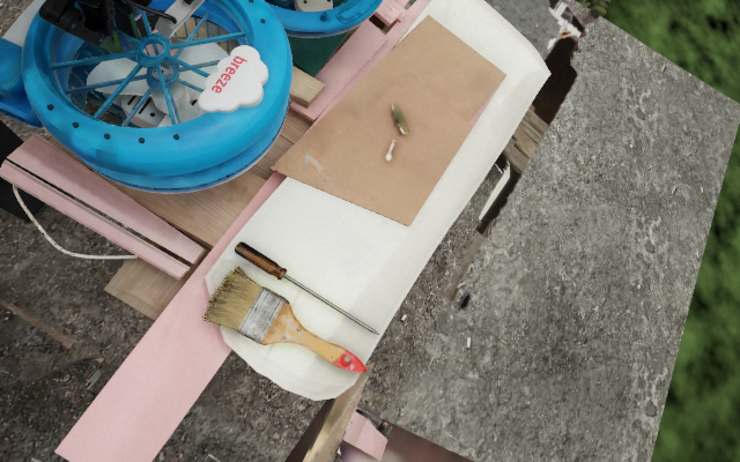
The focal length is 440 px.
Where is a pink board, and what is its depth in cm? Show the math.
Location: (368, 34)
Edges: (327, 62), (349, 81)
Apparent size = √((349 - 327)² + (81 - 62)²) = 29 px
Real size ≈ 4.8 cm
Distance from the camera = focal length · real size / apparent size = 440 · 4.8 / 29 = 72.8 cm
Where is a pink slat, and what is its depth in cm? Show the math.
Location: (66, 168)
Edges: (20, 145), (205, 250)
Apparent size = √((205 - 20)² + (250 - 145)²) = 213 px
Real size ≈ 26.9 cm
Distance from the camera = focal length · real size / apparent size = 440 · 26.9 / 213 = 55.6 cm
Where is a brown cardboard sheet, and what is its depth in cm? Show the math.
Location: (339, 155)
Edges: (348, 91), (447, 166)
Apparent size = √((447 - 348)² + (166 - 91)²) = 124 px
Real size ≈ 20.0 cm
Distance from the camera = focal length · real size / apparent size = 440 · 20.0 / 124 = 71.0 cm
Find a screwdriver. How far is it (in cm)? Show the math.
Location: (260, 258)
Edges: (236, 245), (379, 334)
Apparent size = √((379 - 236)² + (334 - 245)²) = 168 px
Real size ≈ 22.6 cm
Distance from the camera = focal length · real size / apparent size = 440 · 22.6 / 168 = 59.2 cm
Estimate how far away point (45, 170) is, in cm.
57.4
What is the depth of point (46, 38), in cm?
47.1
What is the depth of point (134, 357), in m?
0.574
